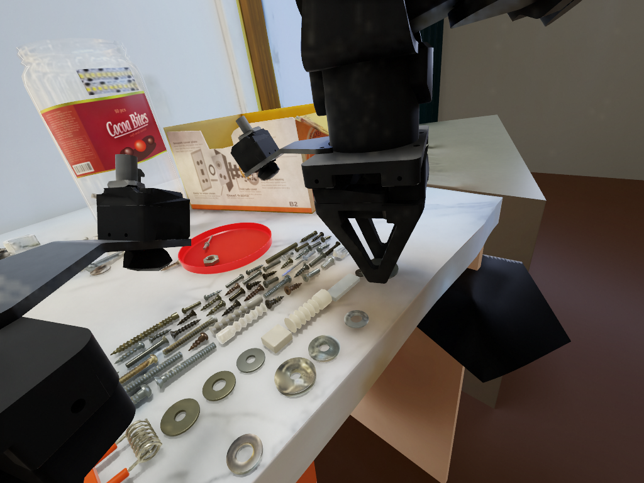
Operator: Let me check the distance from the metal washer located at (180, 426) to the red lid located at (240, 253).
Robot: Approx. 0.190 meters.
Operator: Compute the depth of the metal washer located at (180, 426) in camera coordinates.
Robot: Approx. 0.160 meters.
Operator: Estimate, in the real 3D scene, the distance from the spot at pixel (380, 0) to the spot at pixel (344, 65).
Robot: Approx. 0.032 meters.
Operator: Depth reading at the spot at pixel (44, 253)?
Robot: Approx. 0.094 meters.
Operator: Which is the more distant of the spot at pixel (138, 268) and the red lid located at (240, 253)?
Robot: The red lid located at (240, 253).
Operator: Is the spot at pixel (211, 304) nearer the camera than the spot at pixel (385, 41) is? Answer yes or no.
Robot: No.
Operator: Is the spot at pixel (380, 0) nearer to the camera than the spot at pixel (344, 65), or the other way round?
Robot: The spot at pixel (380, 0).
